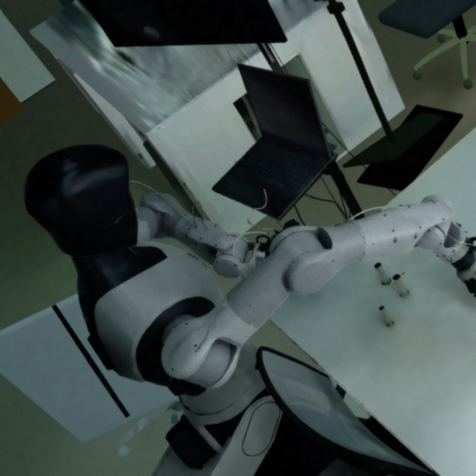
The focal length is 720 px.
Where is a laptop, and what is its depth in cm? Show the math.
Location: (282, 105)
Edges: (266, 214), (294, 76)
Span in the image = sqrt((294 - 266)**2 + (214 - 76)**2) = 141 px
Actual span ~ 39.1 cm
Distance from the camera = focal length * actual span / span in the image = 720 * 39.1 / 141 = 199.7 cm
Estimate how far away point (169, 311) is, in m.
1.472
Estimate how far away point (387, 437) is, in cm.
184.8
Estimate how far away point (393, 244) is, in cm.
144.7
